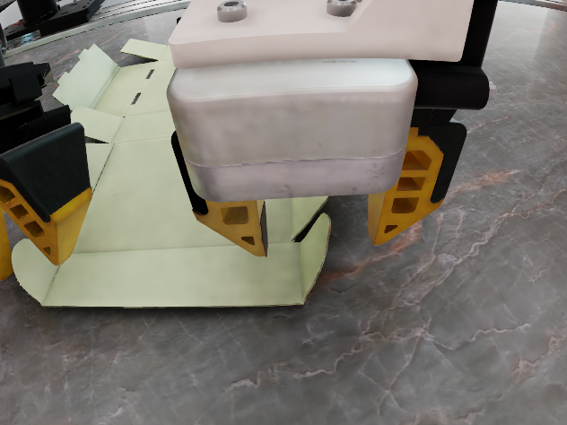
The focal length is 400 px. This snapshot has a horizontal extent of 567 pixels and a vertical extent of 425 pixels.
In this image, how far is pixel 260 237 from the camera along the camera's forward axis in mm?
163

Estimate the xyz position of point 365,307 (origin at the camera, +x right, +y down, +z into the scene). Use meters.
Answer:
(0.039, 0.046, 0.187)

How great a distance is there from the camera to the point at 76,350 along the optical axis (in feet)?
0.60

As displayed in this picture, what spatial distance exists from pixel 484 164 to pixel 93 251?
0.846 ft

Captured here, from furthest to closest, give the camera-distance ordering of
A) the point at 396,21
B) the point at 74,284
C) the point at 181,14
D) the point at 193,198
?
the point at 181,14 → the point at 74,284 → the point at 193,198 → the point at 396,21

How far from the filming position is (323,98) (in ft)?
0.19

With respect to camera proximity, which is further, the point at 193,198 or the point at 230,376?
the point at 230,376

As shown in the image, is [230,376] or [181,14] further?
[181,14]

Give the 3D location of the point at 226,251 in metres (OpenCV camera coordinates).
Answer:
(-0.031, 0.021, 0.213)

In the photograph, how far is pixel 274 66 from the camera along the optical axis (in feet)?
0.21

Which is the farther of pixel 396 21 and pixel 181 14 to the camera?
pixel 181 14

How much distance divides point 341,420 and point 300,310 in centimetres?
5.7

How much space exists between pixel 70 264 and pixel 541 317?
26.5 cm

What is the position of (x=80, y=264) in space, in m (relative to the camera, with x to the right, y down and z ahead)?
(-0.121, 0.028, 0.216)

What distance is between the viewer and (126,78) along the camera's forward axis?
1.202 feet

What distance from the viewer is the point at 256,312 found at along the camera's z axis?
0.19m

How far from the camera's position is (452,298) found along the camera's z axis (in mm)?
185

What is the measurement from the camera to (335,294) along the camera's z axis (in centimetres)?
19.3

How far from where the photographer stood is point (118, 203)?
0.807 ft

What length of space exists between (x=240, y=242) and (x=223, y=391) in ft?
0.22

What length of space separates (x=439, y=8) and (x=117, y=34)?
51.8 cm

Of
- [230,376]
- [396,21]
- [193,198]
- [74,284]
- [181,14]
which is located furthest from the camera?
[181,14]

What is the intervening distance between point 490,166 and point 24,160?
270mm
